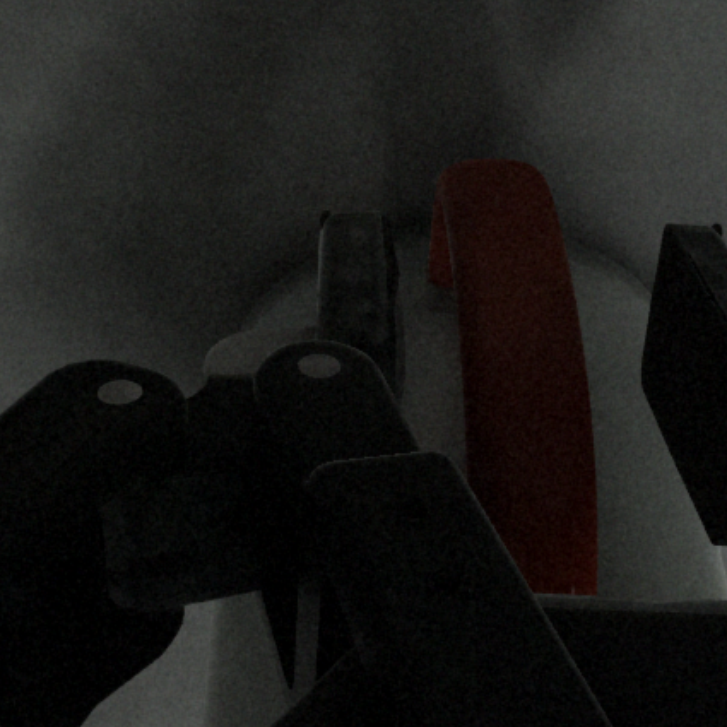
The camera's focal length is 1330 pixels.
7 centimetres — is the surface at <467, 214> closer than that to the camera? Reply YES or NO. NO
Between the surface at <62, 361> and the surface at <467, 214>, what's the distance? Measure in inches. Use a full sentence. The Euclidean distance from the surface at <62, 361> to the surface at <467, 214> measures 4.2 inches.
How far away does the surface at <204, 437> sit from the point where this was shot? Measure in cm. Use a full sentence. Looking through the camera, the surface at <204, 437> is about 12.4 centimetres away.
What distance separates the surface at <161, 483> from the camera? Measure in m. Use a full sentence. Relative to the camera, the surface at <161, 483> sits at a depth of 0.119 metres.
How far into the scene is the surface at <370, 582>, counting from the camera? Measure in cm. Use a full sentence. The surface at <370, 582> is at a depth of 9.2 centimetres.
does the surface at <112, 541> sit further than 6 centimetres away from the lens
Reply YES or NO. YES
